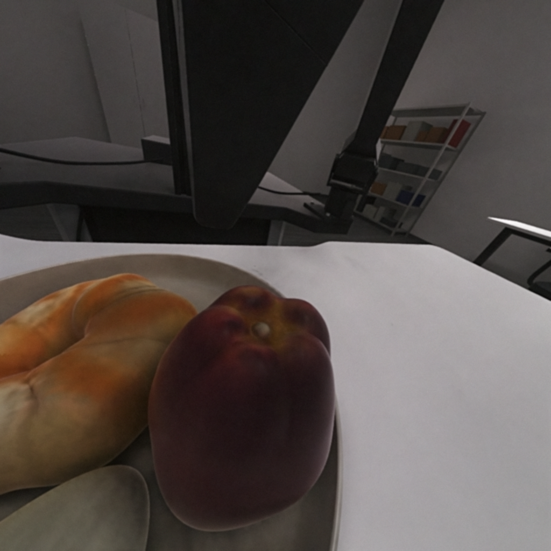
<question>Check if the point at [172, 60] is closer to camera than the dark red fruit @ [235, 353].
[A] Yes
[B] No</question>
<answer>[B]</answer>
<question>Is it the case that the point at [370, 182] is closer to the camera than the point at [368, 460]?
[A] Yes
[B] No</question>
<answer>[B]</answer>
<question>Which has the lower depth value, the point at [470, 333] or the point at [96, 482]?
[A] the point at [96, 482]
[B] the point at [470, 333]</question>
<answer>[A]</answer>
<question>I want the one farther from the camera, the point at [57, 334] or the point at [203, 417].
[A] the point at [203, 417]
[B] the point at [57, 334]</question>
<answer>[B]</answer>
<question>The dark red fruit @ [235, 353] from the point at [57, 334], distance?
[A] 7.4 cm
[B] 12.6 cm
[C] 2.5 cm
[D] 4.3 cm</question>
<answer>[B]</answer>
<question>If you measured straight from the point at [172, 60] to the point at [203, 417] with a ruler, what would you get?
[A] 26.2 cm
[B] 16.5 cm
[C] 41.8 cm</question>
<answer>[C]</answer>
